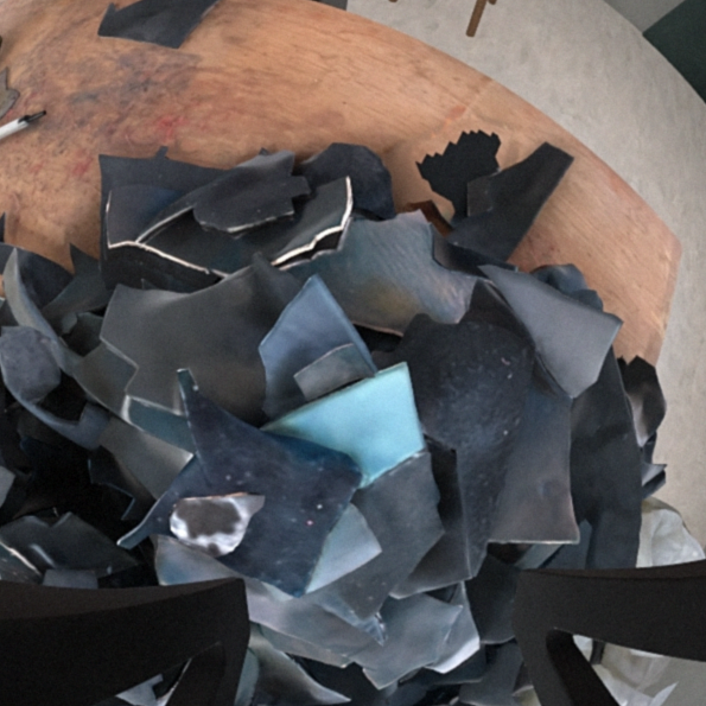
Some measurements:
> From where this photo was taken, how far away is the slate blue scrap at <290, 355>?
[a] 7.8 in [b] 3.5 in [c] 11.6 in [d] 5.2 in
[b] 3.5 in
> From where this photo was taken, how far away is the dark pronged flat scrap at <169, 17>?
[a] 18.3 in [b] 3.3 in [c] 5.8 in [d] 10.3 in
[c] 5.8 in
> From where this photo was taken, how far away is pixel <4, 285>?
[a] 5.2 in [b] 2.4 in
[a] 5.2 in
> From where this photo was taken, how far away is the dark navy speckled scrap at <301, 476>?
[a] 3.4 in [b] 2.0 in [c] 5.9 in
[a] 3.4 in
